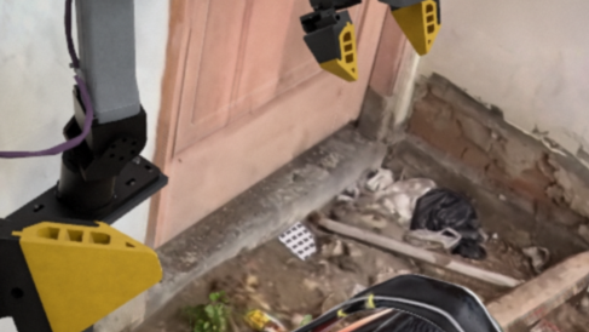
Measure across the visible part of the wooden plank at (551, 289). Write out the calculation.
True size: about 8.3 cm
Edges: (541, 272), (559, 304)
Size in pixels = sqrt((559 - 541)^2 + (304 - 272)^2) = 37 px
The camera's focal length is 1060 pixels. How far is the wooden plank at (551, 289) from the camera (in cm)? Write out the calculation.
Depth = focal length * true size / size in pixels = 1060 * 8.3 / 37 = 237.8 cm
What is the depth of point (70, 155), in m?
1.191
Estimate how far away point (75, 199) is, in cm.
120.2
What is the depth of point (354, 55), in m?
1.099
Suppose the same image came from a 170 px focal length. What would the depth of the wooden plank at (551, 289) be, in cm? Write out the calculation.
Depth = focal length * true size / size in pixels = 170 * 8.3 / 37 = 38.1 cm
